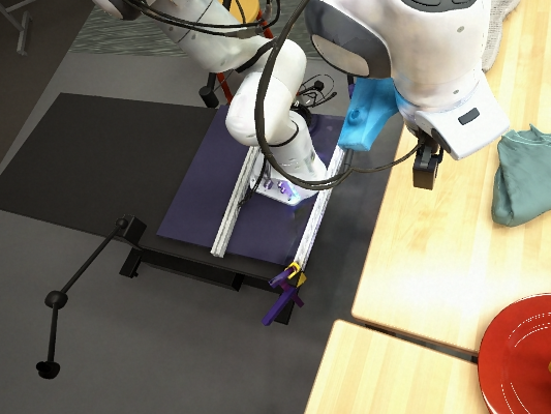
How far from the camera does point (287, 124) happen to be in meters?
0.83

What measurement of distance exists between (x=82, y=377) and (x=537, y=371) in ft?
6.14

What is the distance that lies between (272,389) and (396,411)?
3.508 ft

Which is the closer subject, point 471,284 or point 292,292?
point 471,284

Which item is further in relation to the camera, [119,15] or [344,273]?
[344,273]

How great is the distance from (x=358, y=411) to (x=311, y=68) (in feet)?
7.03

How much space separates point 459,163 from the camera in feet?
2.57

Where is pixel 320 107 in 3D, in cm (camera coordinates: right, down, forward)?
(26.1, -56.9, 224.2)

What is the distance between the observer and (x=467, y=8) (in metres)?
0.29

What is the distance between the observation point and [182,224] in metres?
1.15

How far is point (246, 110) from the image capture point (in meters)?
0.76

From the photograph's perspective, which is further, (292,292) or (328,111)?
(328,111)

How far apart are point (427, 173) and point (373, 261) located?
0.29 m

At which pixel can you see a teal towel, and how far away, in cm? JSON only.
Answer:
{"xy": [526, 178], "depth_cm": 67.6}

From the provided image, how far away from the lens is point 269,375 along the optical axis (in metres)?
1.61

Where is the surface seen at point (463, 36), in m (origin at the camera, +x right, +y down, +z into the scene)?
(0.149, -0.135, 0.305)

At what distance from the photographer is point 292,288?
1.01 metres

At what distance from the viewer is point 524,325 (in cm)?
59.9
